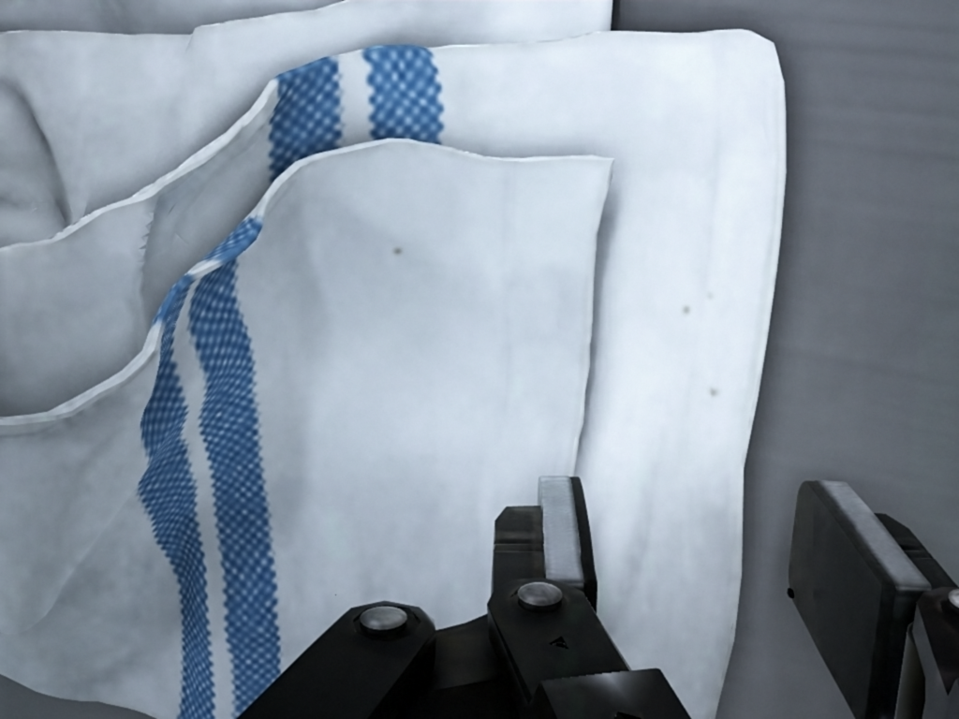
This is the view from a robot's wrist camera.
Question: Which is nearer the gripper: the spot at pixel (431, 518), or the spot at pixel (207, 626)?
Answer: the spot at pixel (431, 518)

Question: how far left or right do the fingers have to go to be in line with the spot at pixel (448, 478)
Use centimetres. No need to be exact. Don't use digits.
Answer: left four centimetres

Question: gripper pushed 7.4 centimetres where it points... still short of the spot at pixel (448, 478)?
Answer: no

